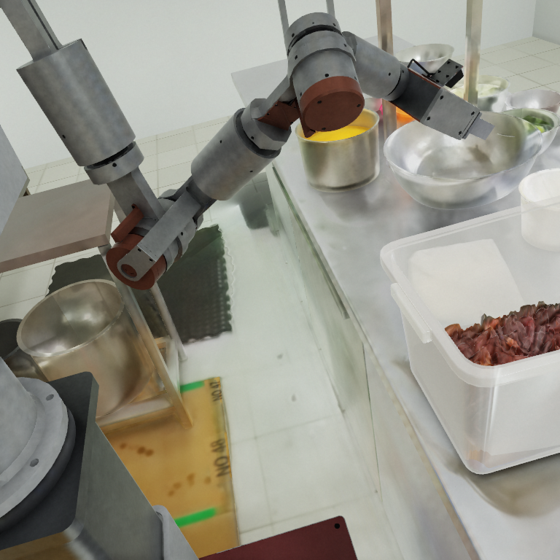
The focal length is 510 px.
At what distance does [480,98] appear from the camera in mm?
1235

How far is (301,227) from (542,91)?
711mm

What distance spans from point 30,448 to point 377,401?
29.14 inches

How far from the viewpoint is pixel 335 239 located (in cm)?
103.5

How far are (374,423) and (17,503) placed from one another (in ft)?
2.84

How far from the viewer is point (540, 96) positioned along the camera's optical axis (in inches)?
51.01

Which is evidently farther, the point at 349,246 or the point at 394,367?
the point at 349,246

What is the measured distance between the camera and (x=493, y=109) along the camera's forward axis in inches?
49.86

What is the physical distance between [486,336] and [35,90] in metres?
0.64

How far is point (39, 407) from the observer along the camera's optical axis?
1.303 feet

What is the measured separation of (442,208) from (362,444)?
719 mm

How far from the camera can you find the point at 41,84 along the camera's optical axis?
1.852ft

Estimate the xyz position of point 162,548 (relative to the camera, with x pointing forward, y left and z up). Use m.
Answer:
(0.554, 0.128, -0.293)

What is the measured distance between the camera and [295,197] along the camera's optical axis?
1.20 meters

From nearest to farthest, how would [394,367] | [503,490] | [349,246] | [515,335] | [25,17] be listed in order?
[25,17] → [503,490] → [515,335] → [394,367] → [349,246]

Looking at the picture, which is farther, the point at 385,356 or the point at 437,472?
the point at 385,356

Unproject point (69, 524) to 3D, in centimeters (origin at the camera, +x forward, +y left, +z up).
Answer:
(34.5, 14.3, -16.6)

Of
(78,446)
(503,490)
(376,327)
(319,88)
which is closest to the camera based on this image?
(78,446)

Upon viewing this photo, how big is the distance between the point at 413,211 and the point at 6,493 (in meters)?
0.90

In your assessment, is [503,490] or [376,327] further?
[376,327]

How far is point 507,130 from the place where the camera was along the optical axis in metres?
1.09

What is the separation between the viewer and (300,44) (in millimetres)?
522

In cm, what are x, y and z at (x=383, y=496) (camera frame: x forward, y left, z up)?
(129.7, -26.3, -55.3)
